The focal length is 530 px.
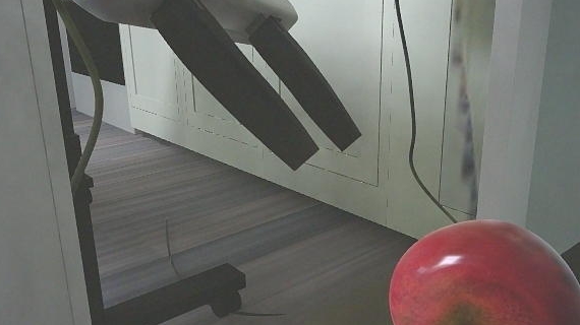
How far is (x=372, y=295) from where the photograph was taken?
107.3 centimetres

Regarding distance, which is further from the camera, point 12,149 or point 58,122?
point 58,122

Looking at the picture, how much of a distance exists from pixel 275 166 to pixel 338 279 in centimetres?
52.4

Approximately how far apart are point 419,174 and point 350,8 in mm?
412

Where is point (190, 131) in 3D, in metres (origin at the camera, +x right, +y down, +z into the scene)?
(-0.360, -0.113, 1.936)

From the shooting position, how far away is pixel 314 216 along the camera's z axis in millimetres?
1460

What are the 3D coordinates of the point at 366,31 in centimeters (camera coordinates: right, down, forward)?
(17.3, -29.4, 120.0)

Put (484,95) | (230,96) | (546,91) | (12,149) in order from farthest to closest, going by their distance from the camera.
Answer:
(484,95) → (12,149) → (546,91) → (230,96)

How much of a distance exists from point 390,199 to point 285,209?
36.4 cm

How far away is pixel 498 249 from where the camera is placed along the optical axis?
208 millimetres

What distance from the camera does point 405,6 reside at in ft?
3.627

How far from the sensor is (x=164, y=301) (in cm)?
90.8

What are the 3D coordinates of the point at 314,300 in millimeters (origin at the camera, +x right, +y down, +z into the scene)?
(50, 274, 1060)

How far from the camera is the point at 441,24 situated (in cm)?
105.0

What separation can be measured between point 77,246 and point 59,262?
0.051m

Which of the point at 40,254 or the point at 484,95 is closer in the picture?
the point at 40,254

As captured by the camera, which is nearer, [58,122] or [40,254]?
[40,254]

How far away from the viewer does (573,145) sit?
1.230 feet

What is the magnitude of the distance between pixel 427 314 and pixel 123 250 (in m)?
1.176

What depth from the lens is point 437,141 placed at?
1.114 meters

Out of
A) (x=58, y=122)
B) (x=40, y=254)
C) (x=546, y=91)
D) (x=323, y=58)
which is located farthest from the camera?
(x=323, y=58)

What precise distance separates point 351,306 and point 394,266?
0.627ft

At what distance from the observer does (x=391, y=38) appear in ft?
3.774
